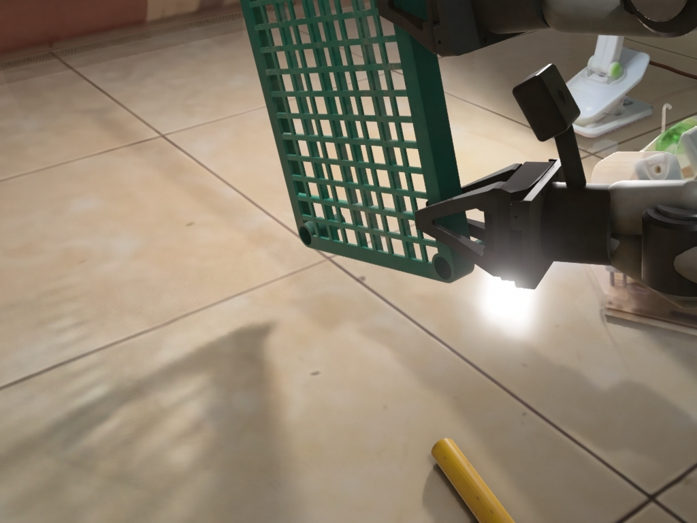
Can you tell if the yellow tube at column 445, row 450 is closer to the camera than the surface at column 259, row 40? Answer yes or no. yes
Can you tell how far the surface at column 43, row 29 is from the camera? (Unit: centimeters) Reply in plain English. I'd say 145 centimeters.
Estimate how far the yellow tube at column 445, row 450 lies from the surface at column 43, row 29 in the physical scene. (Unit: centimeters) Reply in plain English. approx 114 centimeters
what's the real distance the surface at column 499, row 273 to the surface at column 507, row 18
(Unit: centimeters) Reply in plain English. 19 centimeters or so.
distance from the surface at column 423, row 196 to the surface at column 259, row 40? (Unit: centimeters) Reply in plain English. It's about 23 centimeters.
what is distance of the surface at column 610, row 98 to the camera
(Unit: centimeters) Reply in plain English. I'd estimate 115 centimeters.
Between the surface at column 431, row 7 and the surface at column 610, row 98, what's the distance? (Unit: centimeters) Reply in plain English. It's about 68 centimeters.
